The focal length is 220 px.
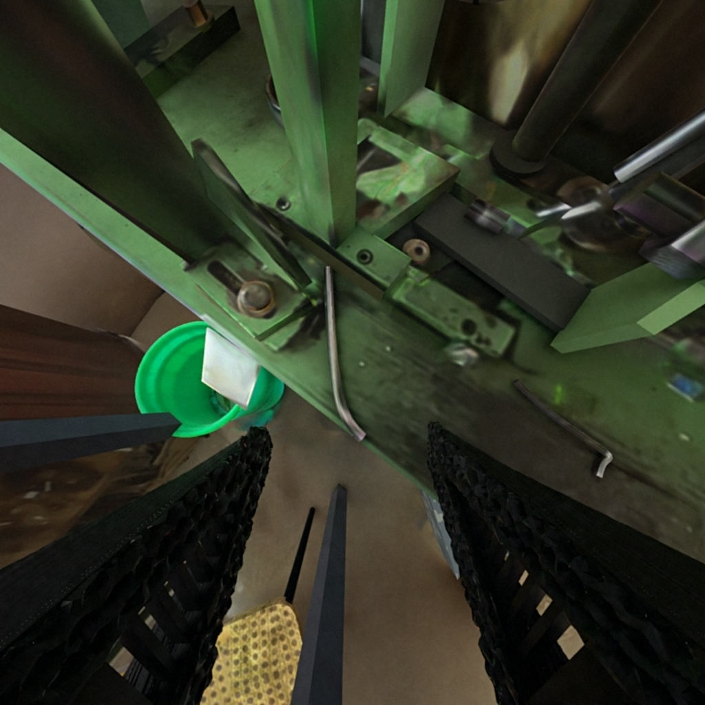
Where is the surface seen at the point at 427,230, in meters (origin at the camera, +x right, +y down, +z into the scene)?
(0.056, -0.091, 0.163)

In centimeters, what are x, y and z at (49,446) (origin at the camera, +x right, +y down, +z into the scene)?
(-38.6, 12.0, 27.7)

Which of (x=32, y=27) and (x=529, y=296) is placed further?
(x=529, y=296)

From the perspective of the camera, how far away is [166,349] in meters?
0.557

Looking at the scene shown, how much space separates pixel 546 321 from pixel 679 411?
10.7 cm

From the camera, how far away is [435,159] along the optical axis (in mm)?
163

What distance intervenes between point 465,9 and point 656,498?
373mm

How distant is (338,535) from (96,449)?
49.7 centimetres

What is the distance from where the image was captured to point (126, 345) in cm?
92.7

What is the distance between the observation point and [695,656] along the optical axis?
23mm

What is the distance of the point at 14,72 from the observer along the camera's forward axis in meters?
0.070

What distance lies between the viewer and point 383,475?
0.835m

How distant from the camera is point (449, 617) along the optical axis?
0.739 metres

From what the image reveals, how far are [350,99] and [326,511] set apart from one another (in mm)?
1002

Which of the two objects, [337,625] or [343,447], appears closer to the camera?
[337,625]

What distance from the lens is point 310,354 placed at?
0.521ft

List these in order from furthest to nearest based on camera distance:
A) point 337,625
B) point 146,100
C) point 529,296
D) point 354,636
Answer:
point 354,636, point 337,625, point 529,296, point 146,100

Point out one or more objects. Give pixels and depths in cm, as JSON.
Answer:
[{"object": "white paper slip", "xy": [237, 367], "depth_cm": 17.4}, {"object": "thin bent metal rod", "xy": [602, 465], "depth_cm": 13.7}, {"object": "dark grey pipe", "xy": [572, 78], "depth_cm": 13.9}, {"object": "green machine", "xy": [89, 99], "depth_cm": 8.3}]
